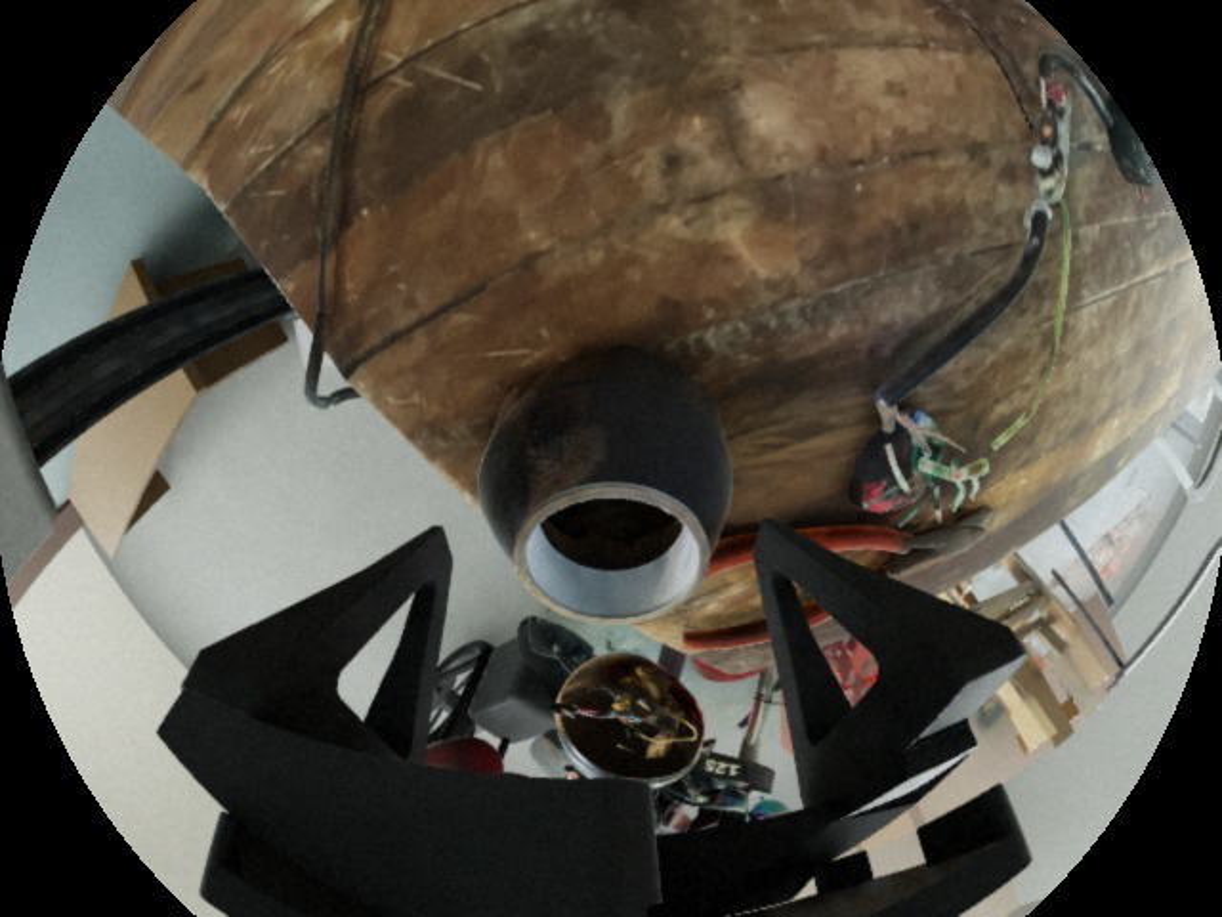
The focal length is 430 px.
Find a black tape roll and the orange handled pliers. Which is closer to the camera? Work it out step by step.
Black tape roll: pixel (594, 423), depth ≈ 10.4 cm
Orange handled pliers: pixel (892, 541), depth ≈ 16.3 cm
Compare the depths: 10.4 < 16.3
Closer: black tape roll
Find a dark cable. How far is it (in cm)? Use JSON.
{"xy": [319, 333], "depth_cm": 11.5}
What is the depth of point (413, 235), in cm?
10.9
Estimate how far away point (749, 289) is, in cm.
12.1
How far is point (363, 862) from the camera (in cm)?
2.4
